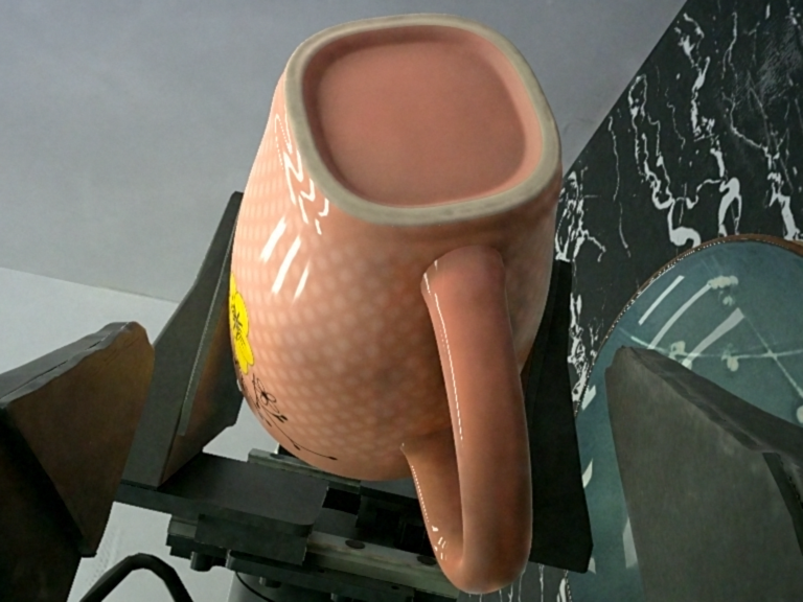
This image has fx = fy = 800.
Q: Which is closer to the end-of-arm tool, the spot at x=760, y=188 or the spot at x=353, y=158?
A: The spot at x=353, y=158.
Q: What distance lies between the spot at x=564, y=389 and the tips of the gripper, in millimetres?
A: About 80 mm.
